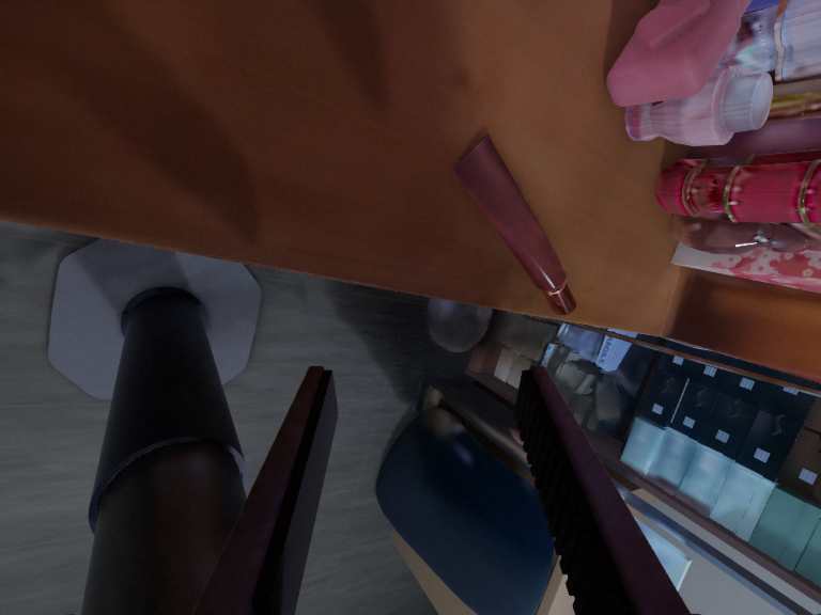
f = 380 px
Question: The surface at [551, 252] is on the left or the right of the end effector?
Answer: The answer is right.

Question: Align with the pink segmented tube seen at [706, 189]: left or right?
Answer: Right.

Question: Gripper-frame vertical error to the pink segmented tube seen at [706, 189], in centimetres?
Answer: The gripper should go 2.6 centimetres up.

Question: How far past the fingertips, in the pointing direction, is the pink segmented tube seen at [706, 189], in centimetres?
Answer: Around 16.5 centimetres to go.

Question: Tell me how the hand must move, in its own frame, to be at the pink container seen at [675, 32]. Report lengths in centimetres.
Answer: It's 12.8 centimetres right, 11.0 centimetres up and 13.6 centimetres forward in the gripper's frame.

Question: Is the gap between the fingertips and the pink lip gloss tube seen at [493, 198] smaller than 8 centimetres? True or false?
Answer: false

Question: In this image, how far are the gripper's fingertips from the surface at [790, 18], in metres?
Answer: Looks like 0.255 metres.

